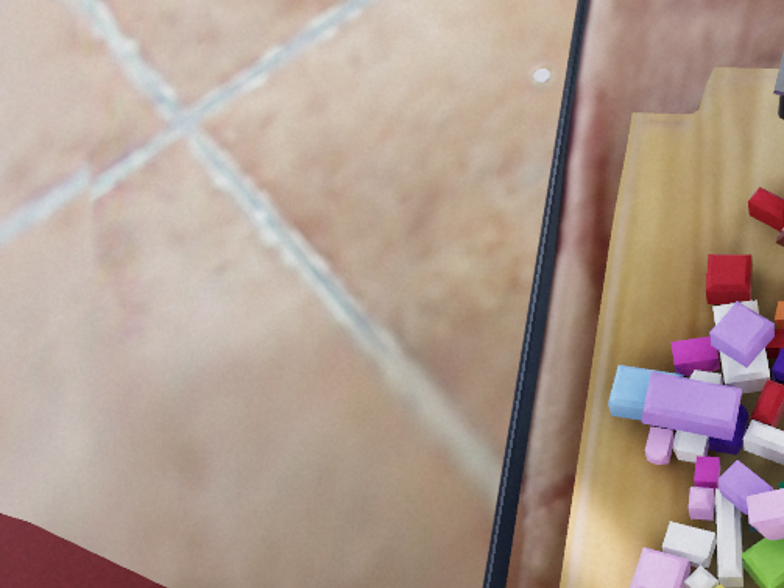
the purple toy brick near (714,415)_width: 18 mm.
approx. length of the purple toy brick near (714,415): 32 mm.
